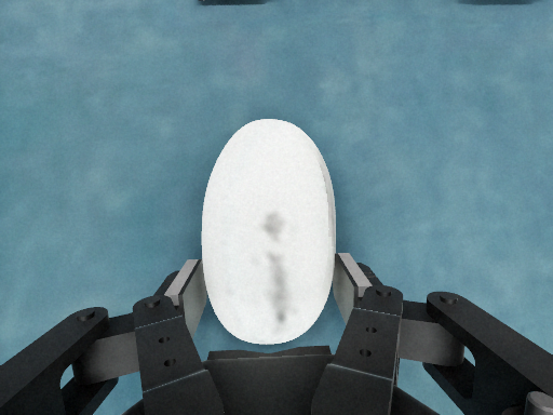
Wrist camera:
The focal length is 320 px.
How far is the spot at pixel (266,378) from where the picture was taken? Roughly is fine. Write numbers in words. Seven centimetres.
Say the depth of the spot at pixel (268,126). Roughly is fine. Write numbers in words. Fourteen centimetres.
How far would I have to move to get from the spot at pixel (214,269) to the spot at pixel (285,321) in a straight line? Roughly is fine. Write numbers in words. Four centimetres.
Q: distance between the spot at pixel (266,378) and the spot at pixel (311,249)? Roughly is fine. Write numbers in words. Six centimetres.
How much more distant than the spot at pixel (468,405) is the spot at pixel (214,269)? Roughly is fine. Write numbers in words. Five centimetres.
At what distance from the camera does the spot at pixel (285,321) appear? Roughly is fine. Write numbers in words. Thirteen centimetres.
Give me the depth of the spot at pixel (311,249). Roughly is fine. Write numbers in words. Thirteen centimetres.
